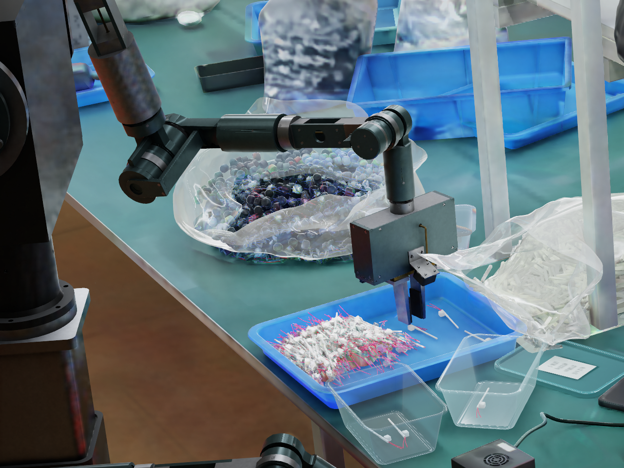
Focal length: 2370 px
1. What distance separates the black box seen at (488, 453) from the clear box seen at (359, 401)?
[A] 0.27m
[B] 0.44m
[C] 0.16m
[A] 0.27m
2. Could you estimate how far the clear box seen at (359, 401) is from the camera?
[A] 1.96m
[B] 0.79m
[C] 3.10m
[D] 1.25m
[C] 3.10m
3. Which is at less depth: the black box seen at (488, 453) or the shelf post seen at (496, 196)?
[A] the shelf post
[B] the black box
[B] the black box
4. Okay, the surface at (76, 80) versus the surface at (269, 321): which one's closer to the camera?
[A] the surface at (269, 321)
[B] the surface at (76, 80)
[A] the surface at (269, 321)
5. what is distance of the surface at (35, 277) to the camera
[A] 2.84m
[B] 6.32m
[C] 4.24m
[A] 2.84m
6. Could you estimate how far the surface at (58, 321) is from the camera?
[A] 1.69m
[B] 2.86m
[B] 2.86m
